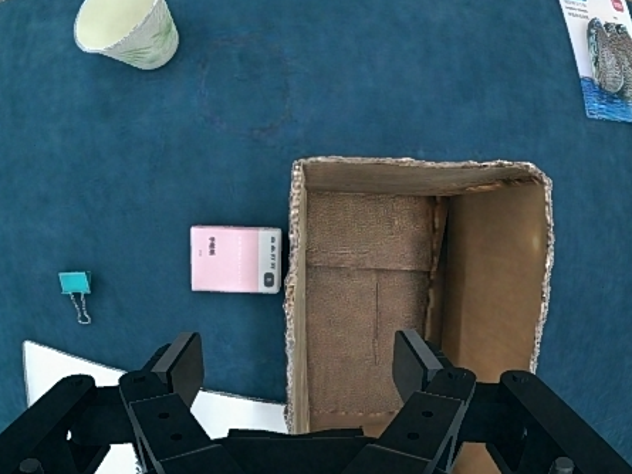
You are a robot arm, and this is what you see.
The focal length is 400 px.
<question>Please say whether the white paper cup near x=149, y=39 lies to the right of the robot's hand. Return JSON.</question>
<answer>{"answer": false}</answer>
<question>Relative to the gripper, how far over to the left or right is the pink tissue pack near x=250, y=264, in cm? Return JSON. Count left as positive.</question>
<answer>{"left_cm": 3.9}</answer>
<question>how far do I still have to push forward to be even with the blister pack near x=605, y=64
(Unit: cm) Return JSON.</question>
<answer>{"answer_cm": 18.1}</answer>
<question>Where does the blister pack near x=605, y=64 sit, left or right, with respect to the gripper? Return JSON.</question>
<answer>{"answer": "right"}</answer>
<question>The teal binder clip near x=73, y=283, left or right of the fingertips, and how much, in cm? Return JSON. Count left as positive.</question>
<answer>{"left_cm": 21.2}</answer>
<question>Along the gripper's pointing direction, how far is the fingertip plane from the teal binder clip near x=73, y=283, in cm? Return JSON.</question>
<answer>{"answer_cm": 17.8}</answer>
